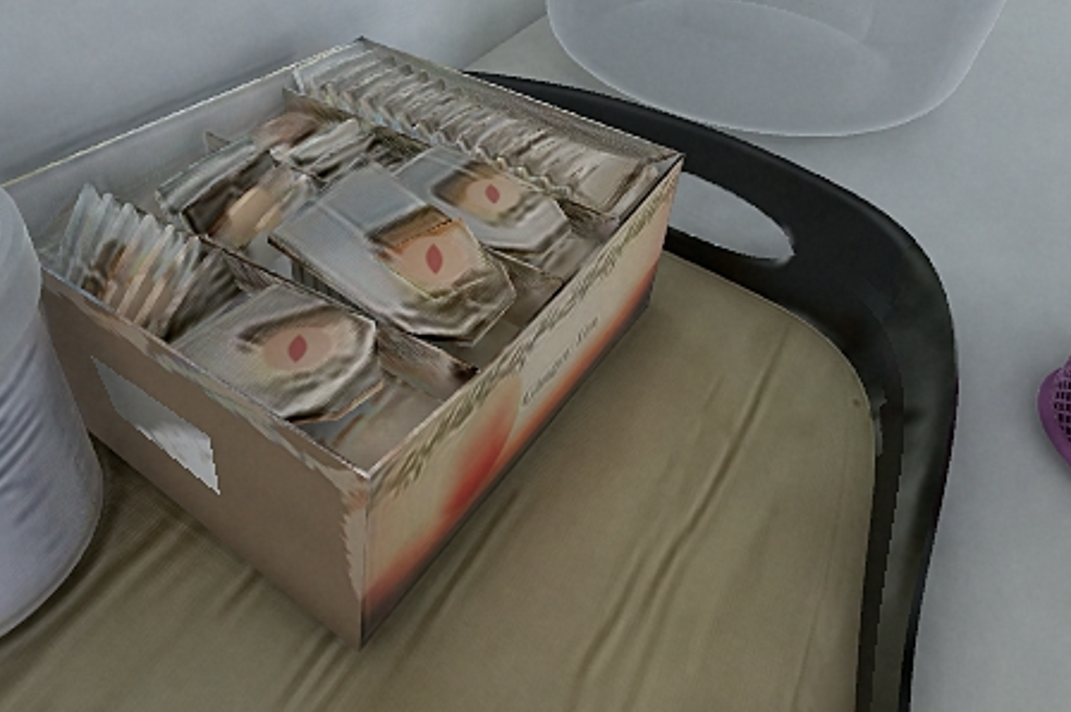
The real-world length of the tea bag at (x=400, y=271) comes to approximately 6.3 cm.
The distance between the lens and the tea bag at (x=400, y=271) is 20.8 cm.
